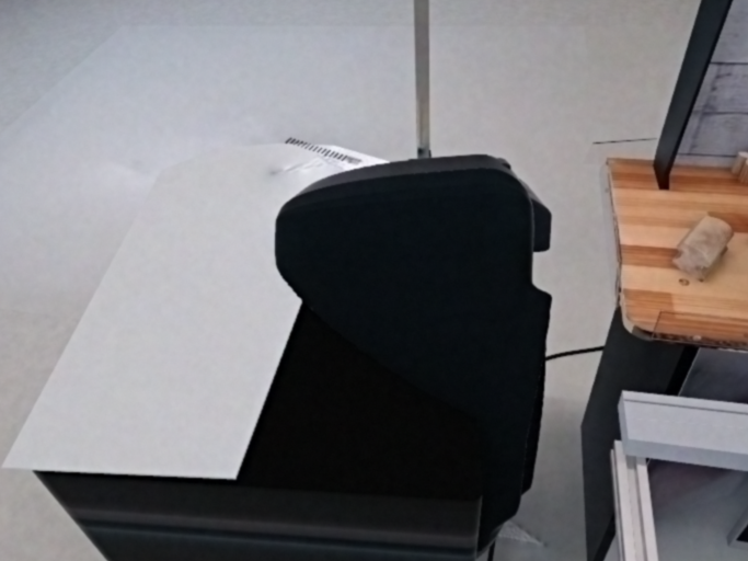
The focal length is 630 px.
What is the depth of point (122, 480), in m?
0.538
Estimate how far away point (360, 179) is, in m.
0.618
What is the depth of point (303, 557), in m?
0.602
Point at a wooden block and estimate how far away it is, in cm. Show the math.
Location: (697, 244)
Opposite edges: (684, 271), (722, 220)
Size in pixels = √((722 − 684)² + (271 − 220)²) = 64 px
Physical size ≈ 5.9 cm
Depth = focal length × physical size ÷ size in pixels = 630 × 5.9 ÷ 64 = 58.1 cm
